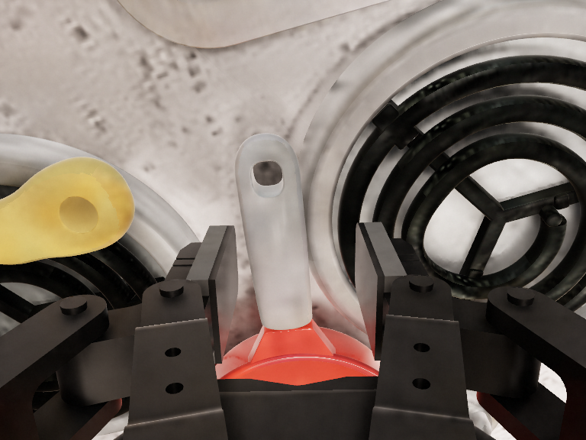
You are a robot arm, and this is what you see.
How far from the camera would you say the knife near x=67, y=191 is (cm)? Leave out the unit.

14.3

How far from the camera would you say pixel x=255, y=101 is (cm)? Leave out the unit.

16.8

How far from the camera would you say pixel x=193, y=188 is (cm)? Leave out the unit.

18.3

How far from the camera would you say pixel x=464, y=305 is (cm)? Leave out the unit.

11.6

How far from the camera would you say pixel x=213, y=300 is (cm)? Leave out the unit.

12.3

How far from the camera would you say pixel x=288, y=169 is (cm)? Leave out the unit.

15.5

